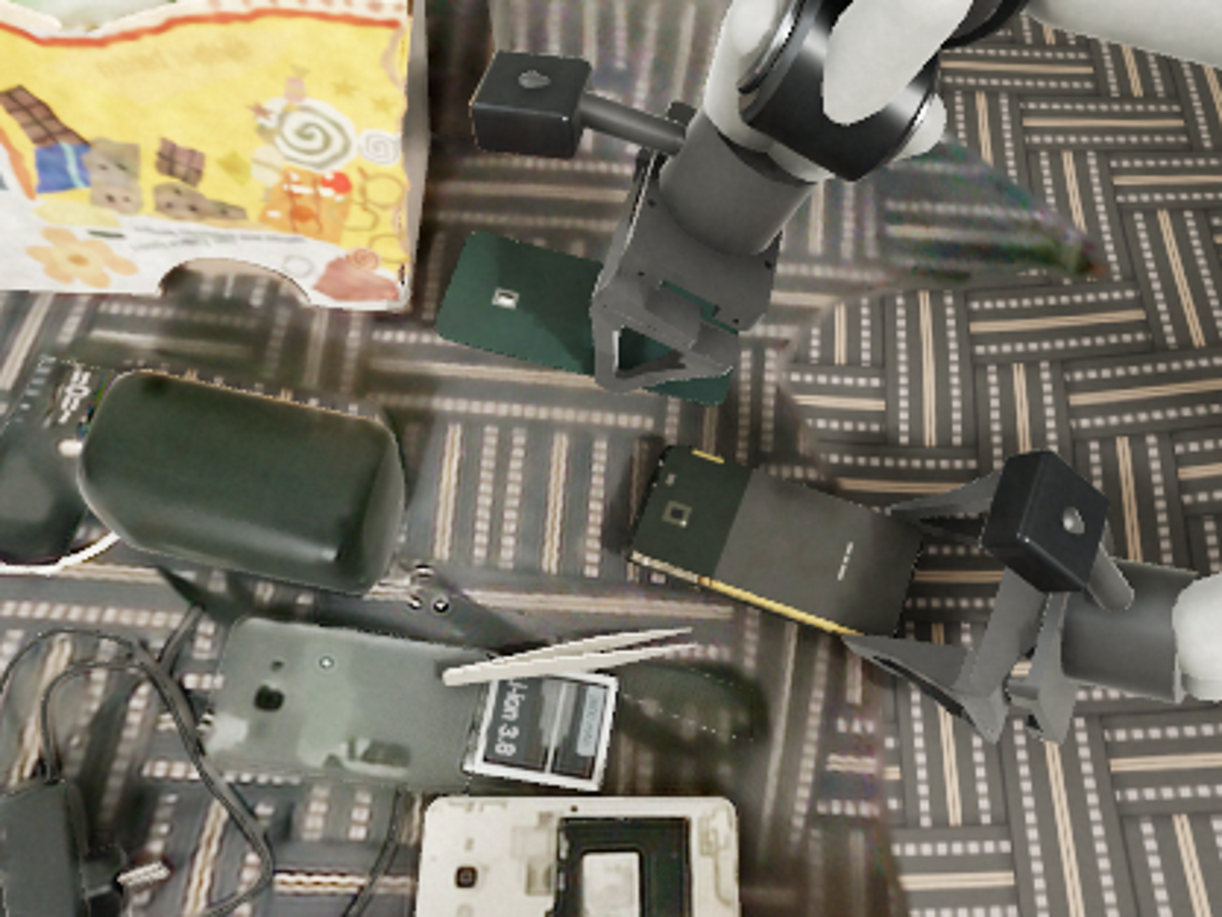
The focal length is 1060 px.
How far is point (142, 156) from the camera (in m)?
0.480
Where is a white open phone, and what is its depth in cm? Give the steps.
Location: (640, 856)
Endpoints: (419, 881), (737, 881)
Size in the image = 737 - 419 = 318 px
Actual size ≈ 14.3 cm
Depth = focal length * actual size / size in the image = 1060 * 14.3 / 318 = 47.7 cm
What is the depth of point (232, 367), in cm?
56.0
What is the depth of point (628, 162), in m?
0.648
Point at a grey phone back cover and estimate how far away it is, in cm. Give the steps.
Location: (259, 716)
Endpoints: (214, 683), (480, 728)
Size in the image = sqrt((480 - 214)^2 + (728 - 683)^2) = 270 px
Actual size ≈ 12.2 cm
Depth = focal length * actual size / size in the image = 1060 * 12.2 / 270 = 47.9 cm
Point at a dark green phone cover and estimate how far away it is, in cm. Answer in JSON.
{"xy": [549, 323], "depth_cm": 52.3}
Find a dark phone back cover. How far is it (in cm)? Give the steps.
Location: (848, 578)
Endpoints: (650, 495), (907, 585)
Size in the image = sqrt((907 - 650)^2 + (585 - 495)^2) = 272 px
Actual size ≈ 13.6 cm
Depth = focal length * actual size / size in the image = 1060 * 13.6 / 272 = 53.0 cm
